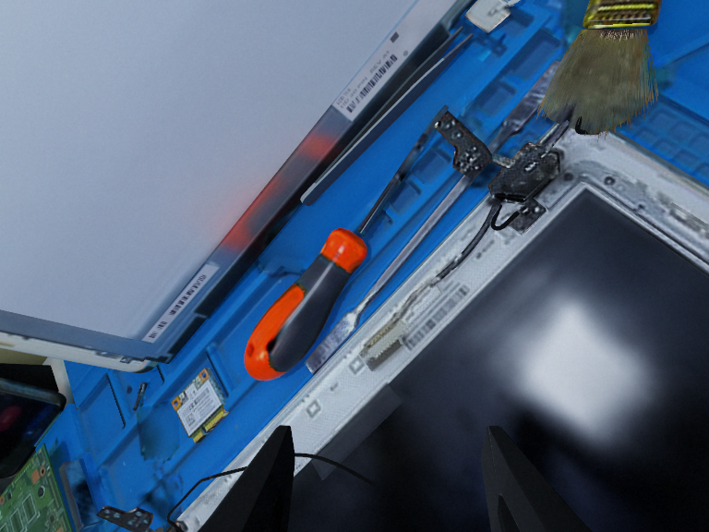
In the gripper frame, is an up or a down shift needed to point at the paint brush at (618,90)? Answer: Up
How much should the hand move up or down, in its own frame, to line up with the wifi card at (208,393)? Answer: 7.6 cm down
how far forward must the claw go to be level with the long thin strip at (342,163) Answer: 13.2 cm
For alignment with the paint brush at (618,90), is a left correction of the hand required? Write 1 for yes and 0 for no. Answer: 0
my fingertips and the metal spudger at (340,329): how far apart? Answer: 8.7 cm
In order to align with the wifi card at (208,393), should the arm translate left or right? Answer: Left
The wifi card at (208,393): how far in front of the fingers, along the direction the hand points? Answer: 8.6 cm
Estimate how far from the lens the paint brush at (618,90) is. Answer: 14.2 cm
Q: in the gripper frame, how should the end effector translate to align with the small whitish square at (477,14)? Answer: 4.3 cm right, 9.8 cm up
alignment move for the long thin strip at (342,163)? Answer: 1.9 cm left, 3.4 cm up
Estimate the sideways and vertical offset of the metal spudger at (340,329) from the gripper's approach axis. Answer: 2.0 cm left, 2.7 cm down
